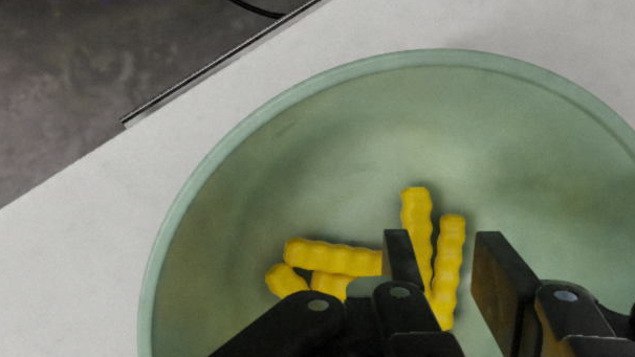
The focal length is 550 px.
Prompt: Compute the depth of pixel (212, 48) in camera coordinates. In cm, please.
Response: about 107.0 centimeters

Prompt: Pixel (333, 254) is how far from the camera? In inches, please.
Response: about 8.9 inches

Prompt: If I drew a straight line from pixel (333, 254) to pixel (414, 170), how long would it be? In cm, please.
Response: about 4.9 centimeters

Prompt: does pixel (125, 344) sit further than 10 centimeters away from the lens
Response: yes

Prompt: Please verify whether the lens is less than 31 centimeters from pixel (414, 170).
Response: yes

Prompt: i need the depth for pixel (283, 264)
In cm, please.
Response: about 22.3 centimeters

